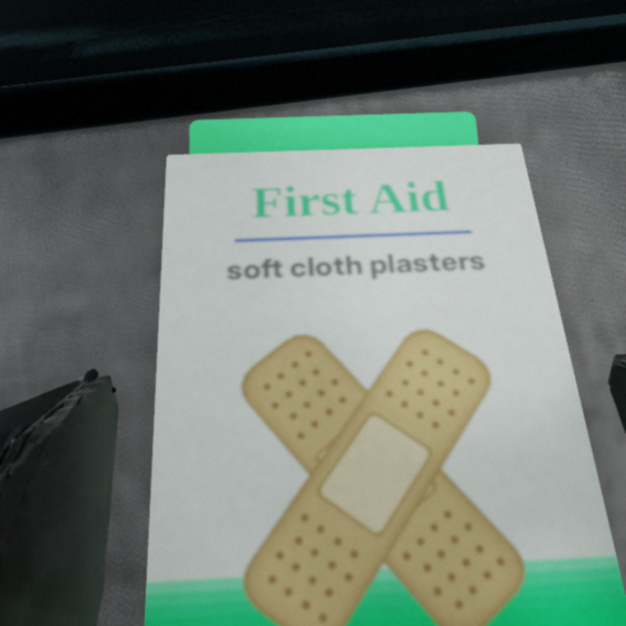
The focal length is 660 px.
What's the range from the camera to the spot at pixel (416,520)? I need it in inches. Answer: The spot at pixel (416,520) sits about 3.6in away.
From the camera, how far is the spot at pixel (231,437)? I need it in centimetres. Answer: I'd estimate 9.7cm.
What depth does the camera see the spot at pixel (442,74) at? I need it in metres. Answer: Depth: 0.154m.
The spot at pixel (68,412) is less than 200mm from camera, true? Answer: Yes
